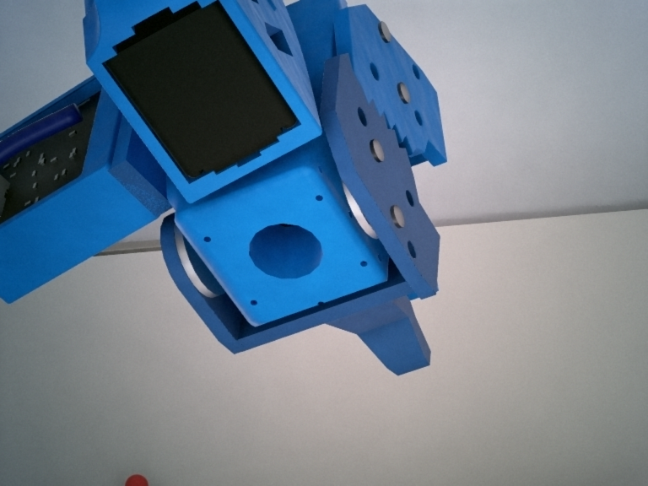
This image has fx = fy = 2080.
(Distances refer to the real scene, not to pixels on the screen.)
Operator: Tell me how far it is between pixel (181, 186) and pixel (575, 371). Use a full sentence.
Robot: A straight line from pixel (181, 186) to pixel (575, 371) would be 397 mm long.
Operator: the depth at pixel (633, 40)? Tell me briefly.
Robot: The distance between the lens and pixel (633, 40) is 828 mm.
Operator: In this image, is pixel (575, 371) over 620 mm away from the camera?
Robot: Yes.
